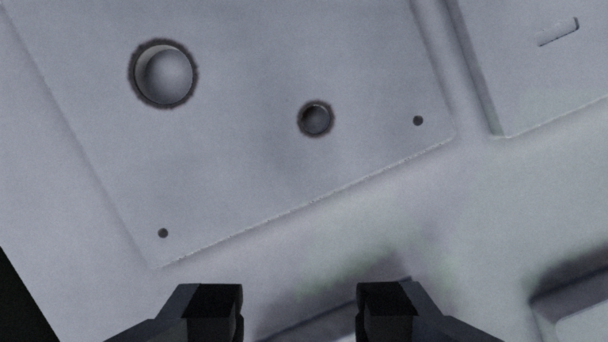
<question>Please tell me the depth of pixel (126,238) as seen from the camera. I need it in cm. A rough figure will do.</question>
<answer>12</answer>
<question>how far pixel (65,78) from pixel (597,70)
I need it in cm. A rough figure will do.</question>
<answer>17</answer>
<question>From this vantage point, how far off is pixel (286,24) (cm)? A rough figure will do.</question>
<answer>11</answer>
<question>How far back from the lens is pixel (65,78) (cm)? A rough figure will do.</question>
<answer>11</answer>
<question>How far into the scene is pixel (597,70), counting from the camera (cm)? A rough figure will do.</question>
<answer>11</answer>
